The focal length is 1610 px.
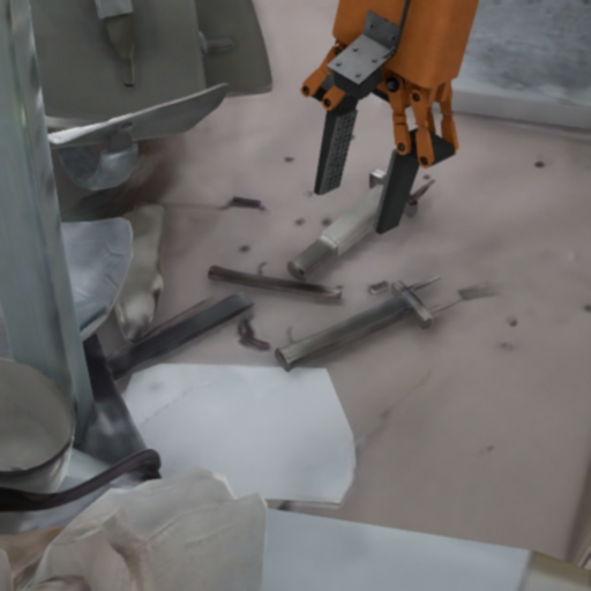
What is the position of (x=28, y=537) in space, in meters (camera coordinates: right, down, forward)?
(-0.145, 0.131, 0.876)

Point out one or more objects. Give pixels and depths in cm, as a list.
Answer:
- curved dark brown rod [7, 503]: 88.4 cm
- thin dark brown rod [284, 284]: 108.9 cm

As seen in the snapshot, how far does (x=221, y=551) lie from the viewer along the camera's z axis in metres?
0.825

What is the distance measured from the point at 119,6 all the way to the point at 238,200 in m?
0.161

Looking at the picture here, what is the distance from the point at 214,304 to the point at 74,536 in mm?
287

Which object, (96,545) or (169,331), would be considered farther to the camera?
(169,331)

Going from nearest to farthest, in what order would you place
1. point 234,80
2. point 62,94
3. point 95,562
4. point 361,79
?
point 95,562 → point 361,79 → point 62,94 → point 234,80

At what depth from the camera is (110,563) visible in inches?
31.88

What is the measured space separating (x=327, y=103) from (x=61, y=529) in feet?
1.165

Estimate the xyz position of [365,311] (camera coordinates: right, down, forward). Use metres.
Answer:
(0.046, 0.010, 1.071)

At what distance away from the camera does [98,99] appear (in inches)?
44.78

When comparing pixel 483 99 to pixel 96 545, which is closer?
pixel 96 545

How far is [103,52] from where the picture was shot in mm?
1161

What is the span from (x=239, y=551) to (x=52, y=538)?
0.372 ft

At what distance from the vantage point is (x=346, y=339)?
105.6cm

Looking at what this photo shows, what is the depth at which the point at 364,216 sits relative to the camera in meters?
1.122

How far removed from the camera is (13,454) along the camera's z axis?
0.950 m

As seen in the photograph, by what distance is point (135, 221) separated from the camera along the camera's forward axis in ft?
3.689
